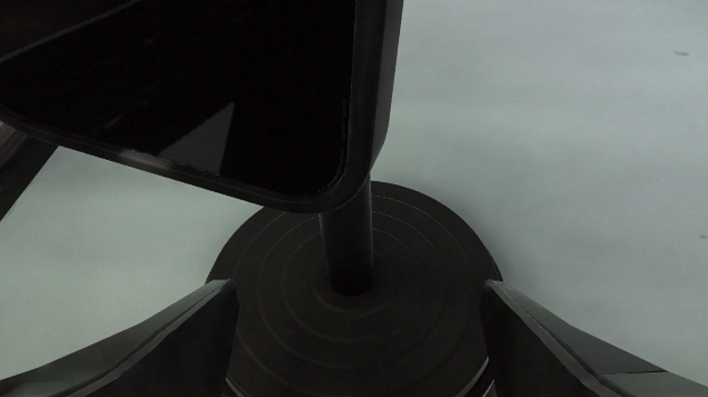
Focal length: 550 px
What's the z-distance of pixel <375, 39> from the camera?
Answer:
Close to 6.2 cm.
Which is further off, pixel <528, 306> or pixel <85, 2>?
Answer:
It would be pixel <528, 306>.
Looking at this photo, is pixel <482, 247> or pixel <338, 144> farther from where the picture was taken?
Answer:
Probably pixel <482, 247>.
